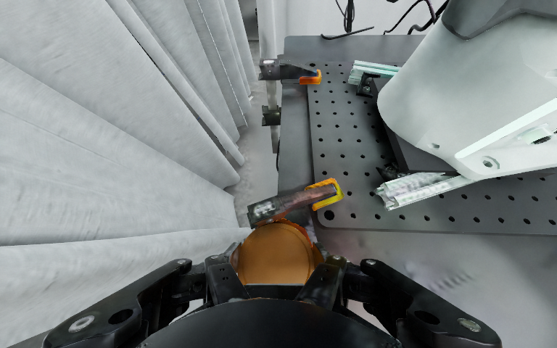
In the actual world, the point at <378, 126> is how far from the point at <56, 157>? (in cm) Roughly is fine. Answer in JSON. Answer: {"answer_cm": 50}
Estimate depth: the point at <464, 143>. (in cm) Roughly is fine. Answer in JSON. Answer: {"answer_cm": 15}
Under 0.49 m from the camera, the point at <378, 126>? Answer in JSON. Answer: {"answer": true}
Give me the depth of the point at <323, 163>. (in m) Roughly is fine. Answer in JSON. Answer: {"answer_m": 0.20}
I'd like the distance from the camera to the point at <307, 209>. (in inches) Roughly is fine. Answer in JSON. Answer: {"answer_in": 8}
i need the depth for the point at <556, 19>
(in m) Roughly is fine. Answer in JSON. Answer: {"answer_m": 0.09}
